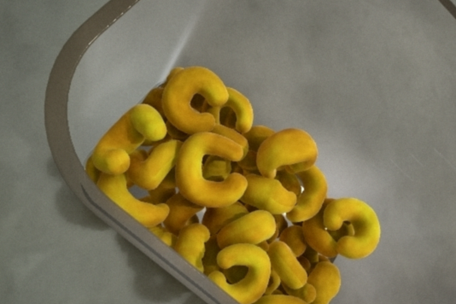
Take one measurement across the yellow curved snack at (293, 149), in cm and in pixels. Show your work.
Actual size ≈ 3.0 cm
Endpoints: (256, 159), (315, 144)
Size in pixels = sqrt((315 - 256)^2 + (159 - 144)^2) = 61 px
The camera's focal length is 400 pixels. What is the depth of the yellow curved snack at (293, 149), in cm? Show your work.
Distance = focal length * actual size / size in pixels = 400 * 3.0 / 61 = 19.7 cm
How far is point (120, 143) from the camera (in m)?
0.186
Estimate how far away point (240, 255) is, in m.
0.178
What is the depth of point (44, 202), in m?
0.200
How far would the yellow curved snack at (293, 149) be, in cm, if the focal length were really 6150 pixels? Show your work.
Distance = focal length * actual size / size in pixels = 6150 * 3.0 / 61 = 302.5 cm
